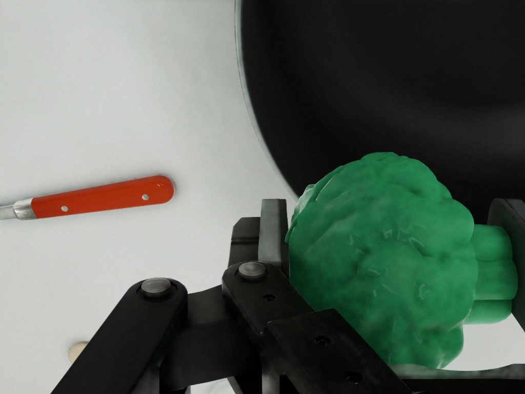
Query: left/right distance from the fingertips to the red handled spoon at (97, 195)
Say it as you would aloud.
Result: Left one hundred thirty millimetres
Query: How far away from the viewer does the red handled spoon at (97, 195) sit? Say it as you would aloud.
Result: Three hundred sixty-one millimetres
